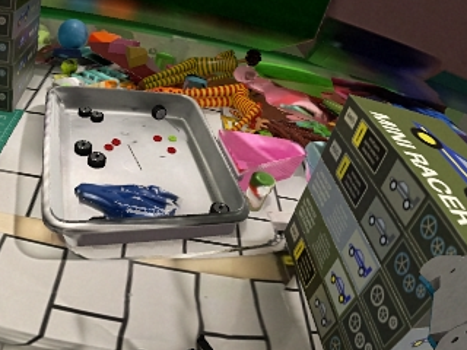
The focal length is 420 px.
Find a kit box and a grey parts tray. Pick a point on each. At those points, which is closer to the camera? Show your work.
Kit box: pixel (435, 172), depth ≈ 31.7 cm
Grey parts tray: pixel (196, 183), depth ≈ 56.4 cm
Depths: 31.7 < 56.4
Closer to the camera: kit box
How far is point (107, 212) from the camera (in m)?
0.462
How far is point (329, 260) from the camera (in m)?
0.410
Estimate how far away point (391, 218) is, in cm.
32.5
